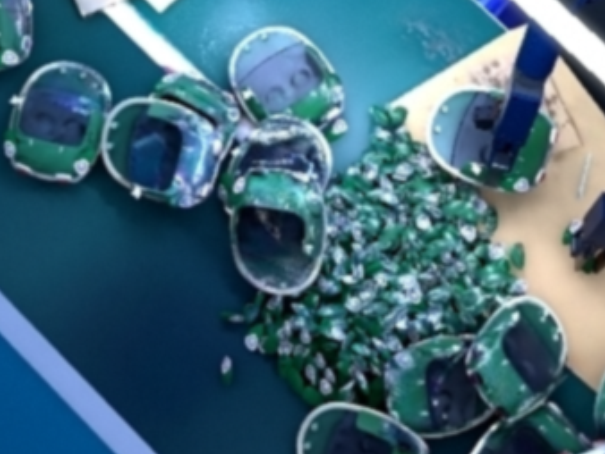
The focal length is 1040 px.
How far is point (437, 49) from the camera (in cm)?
158.0
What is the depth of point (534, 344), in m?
1.47
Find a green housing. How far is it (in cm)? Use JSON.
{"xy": [505, 365], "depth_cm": 140.4}
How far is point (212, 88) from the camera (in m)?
1.54
